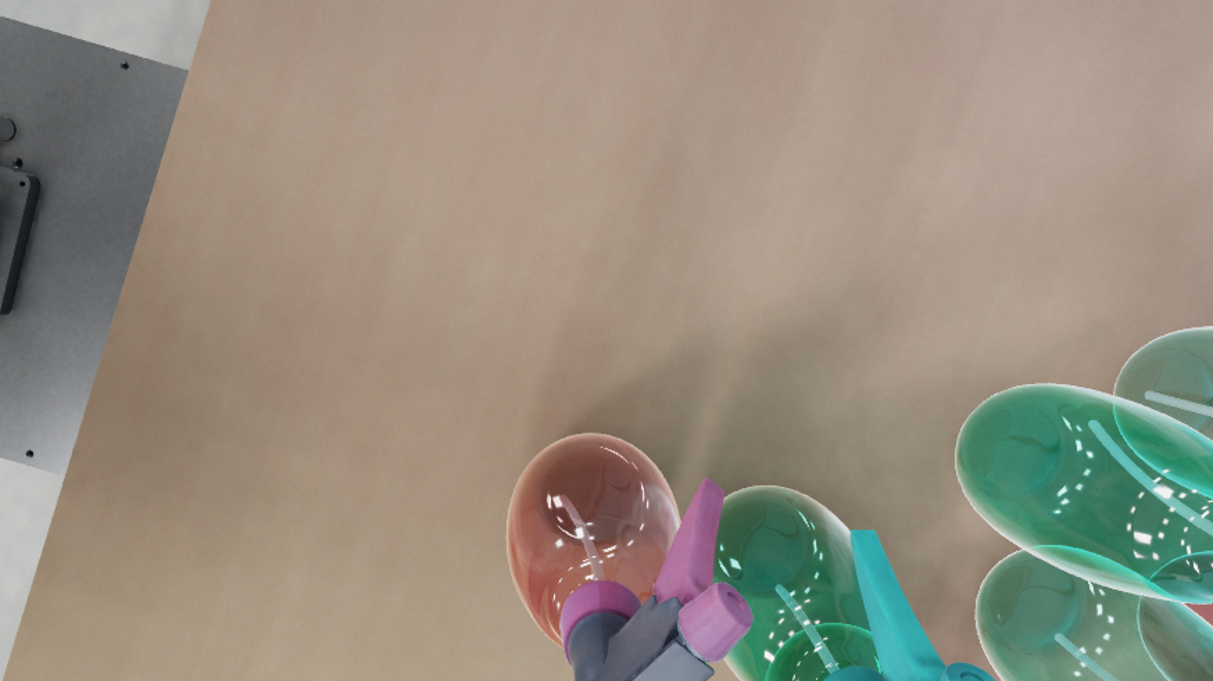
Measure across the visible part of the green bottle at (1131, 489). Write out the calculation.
Actual size: about 7.7 cm
Endpoints: (1100, 583), (1157, 412)
Size in pixels = sqrt((1157 - 1100)^2 + (583 - 412)^2) = 180 px
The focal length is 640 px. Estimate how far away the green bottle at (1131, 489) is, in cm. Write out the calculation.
Depth = focal length * actual size / size in pixels = 640 * 7.7 / 180 = 27.4 cm
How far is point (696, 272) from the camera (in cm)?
35.5
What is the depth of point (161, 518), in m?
0.367
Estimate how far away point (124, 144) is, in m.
0.745
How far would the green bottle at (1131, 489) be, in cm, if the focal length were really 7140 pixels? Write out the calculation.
Depth = focal length * actual size / size in pixels = 7140 * 7.7 / 180 = 305.4 cm
